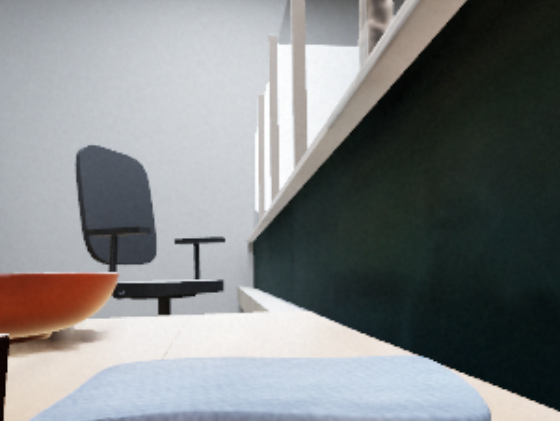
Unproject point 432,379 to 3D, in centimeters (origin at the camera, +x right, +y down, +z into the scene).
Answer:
(4.1, 4.6, 11.7)

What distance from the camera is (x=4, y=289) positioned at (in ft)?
1.06

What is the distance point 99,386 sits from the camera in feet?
0.41

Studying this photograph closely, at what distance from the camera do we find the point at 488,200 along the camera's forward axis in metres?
0.43

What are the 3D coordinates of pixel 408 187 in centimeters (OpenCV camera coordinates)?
(18.3, -3.2, 62.9)

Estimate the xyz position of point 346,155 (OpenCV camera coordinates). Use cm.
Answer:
(14.4, -11.4, 95.4)

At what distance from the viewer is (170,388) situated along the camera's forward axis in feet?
0.39

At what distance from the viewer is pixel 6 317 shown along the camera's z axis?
33.1 cm

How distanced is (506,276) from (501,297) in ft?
0.07

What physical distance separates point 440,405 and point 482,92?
1.394 ft

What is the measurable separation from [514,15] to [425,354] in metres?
0.40

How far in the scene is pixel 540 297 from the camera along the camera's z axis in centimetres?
35.3

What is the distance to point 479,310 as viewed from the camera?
1.451 feet

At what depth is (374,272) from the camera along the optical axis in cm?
76.6

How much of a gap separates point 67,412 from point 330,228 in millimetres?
1013

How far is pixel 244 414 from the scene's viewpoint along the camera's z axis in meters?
0.10
